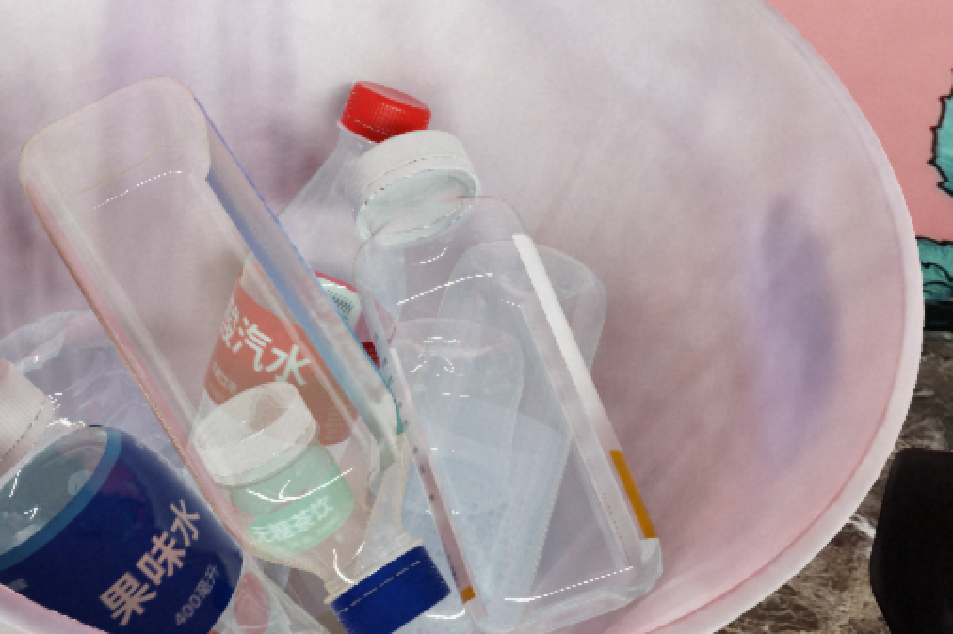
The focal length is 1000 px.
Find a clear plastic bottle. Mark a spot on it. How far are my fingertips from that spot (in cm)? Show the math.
Where the fingertips would meet: pixel (373, 526), depth: about 9.3 cm
Clear plastic bottle: pixel (315, 471), depth: about 26.5 cm
Ahead = object depth - fingertip depth = 26.5 - 9.3 = 17.2 cm
Right of the fingertips: about -1.1 cm
Down from the fingertips: about 1.1 cm
Straight-line distance = sqrt(ahead^2 + right^2 + down^2) = sqrt(17.2^2 + (-1.1)^2 + 1.1^2) = 17.3 cm
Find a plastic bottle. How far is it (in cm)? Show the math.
Location: (477, 343)
Edges: (423, 171), (577, 622)
Apparent size = sqrt((577 - 423)^2 + (622 - 171)^2) = 477 px
Real size: about 13.8 cm
Distance from the camera = focal length * real size / apparent size = 1000 * 13.8 / 477 = 28.9 cm
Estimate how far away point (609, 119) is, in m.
0.321
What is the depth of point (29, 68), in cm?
30.1
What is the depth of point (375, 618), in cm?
26.9
